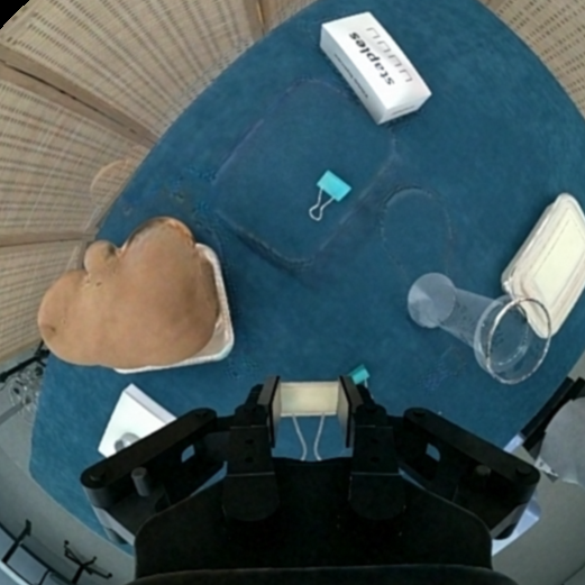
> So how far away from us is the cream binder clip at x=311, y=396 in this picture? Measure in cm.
14.8
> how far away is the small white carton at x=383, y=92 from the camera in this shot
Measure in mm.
244
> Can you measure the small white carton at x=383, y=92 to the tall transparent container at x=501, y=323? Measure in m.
0.253
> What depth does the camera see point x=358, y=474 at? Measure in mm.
57
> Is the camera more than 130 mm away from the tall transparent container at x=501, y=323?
Yes.
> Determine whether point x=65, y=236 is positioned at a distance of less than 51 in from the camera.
Yes.
